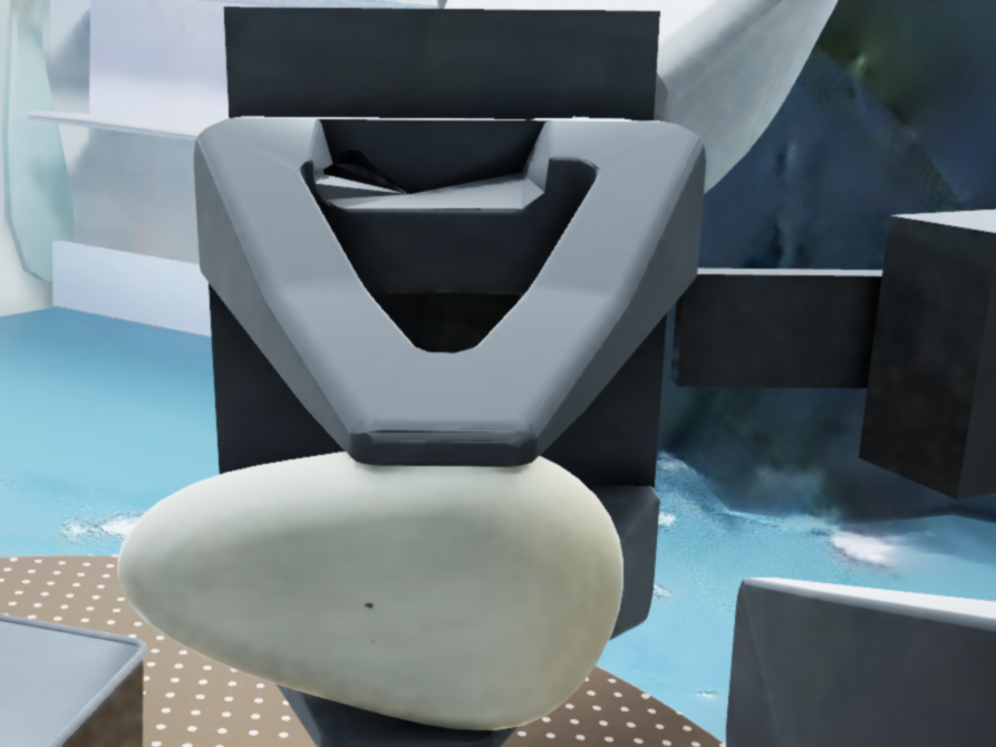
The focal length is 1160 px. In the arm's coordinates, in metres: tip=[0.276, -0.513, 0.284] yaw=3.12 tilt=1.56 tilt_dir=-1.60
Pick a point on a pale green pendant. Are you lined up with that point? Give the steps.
Pale green pendant: at (273, 550)
Going straight down, the gripper lands: below the picture
Offset right in the picture ≈ -0.006 m
Offset up in the picture ≈ 0.012 m
Picture right, in the arm's axes = (cos(yaw), sin(yaw)) = (cos(3.12), sin(3.12)) = (-1.000, 0.022)
Picture up, in the arm's axes = (-sin(yaw), cos(yaw)) = (-0.022, -1.000)
Move = offset right · picture right + offset up · picture up = -0.006 · (-1.000, 0.022) + 0.012 · (-0.022, -1.000) = (0.006, -0.012) m
New position = tip + move = (0.276, -0.513) + (0.006, -0.012) = (0.282, -0.525) m
Distance to move = √(0.006² + (-0.012)²) = 0.013 m
Lined up (within 0.02 m)? 0.013 < 0.02, so yes
